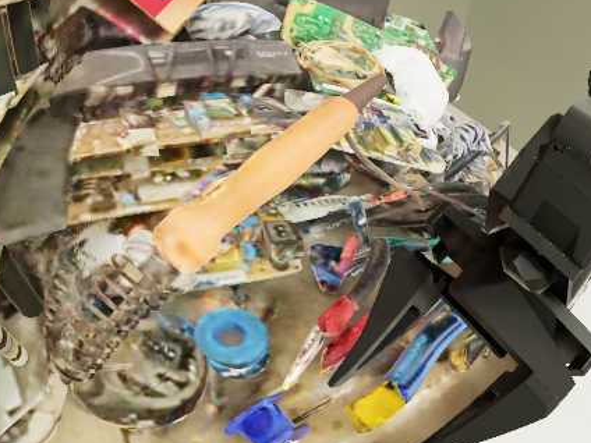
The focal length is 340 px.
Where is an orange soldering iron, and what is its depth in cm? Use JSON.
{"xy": [197, 237], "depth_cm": 14.5}
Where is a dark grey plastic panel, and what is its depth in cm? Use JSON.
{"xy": [152, 68], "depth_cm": 22.7}
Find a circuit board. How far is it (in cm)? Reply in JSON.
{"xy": [179, 127], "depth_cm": 23.6}
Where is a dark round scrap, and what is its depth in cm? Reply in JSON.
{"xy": [151, 372], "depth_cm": 20.9}
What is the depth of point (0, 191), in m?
0.13
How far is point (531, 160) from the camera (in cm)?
12.6
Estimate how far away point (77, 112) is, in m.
0.23
